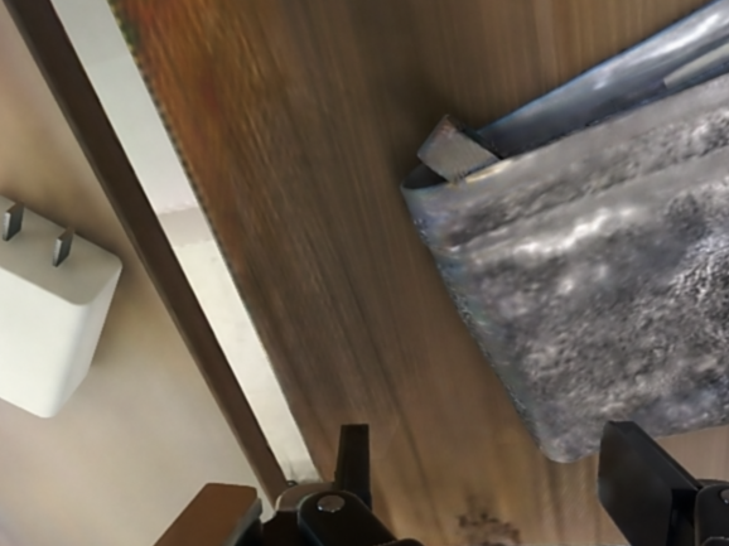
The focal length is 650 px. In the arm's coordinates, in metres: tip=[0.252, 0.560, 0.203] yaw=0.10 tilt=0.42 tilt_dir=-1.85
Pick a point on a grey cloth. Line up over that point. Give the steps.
Grey cloth: at (727, 284)
Where the gripper would land: (483, 225)
Offset right in the picture ~ 0.098 m
Offset up in the picture ~ -0.019 m
Picture right, in the arm's axes = (cos(yaw), sin(yaw)) = (cos(0.10), sin(0.10)) = (0.995, 0.100)
Picture up, in the arm's axes = (-sin(yaw), cos(yaw)) = (-0.100, 0.995)
Move = offset right * picture right + offset up * picture up = 0.098 * (0.995, 0.100) + (-0.019) * (-0.100, 0.995) = (0.099, -0.009) m
Target = tip + move = (0.252, 0.560) + (0.099, -0.009) = (0.351, 0.551) m
Distance to move = sqrt(0.099**2 + (-0.009)**2) = 0.099 m
Already lined up (within 0.02 m)? 0.099 >= 0.02, so no
